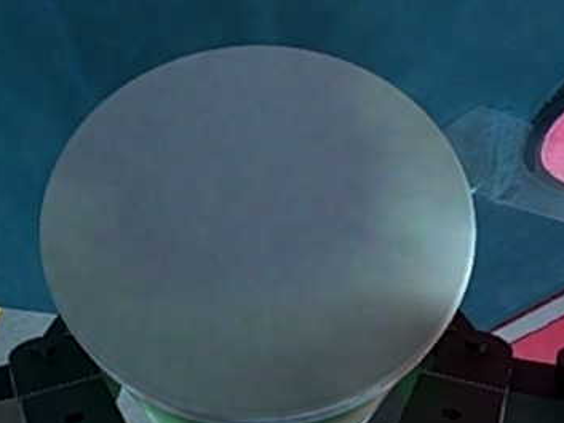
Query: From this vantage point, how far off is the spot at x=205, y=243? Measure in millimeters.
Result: about 87 mm
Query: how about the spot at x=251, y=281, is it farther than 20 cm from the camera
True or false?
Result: false
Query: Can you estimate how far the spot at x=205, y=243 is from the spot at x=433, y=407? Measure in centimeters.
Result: about 4.0 cm
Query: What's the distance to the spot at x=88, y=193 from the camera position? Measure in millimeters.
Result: about 91 mm
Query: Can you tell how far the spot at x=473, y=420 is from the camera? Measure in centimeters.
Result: about 8.0 cm
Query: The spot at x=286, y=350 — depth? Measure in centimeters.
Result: about 7.9 cm
